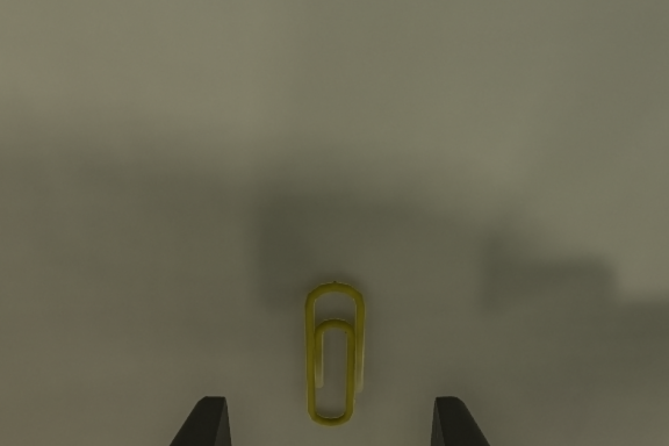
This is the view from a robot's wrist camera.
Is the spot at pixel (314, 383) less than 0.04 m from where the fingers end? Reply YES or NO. YES
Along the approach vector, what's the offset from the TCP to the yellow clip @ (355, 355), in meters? 0.014 m
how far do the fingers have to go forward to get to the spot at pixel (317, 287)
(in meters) 0.014 m
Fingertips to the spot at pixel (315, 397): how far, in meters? 0.018 m
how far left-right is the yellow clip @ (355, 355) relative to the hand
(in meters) 0.003 m right
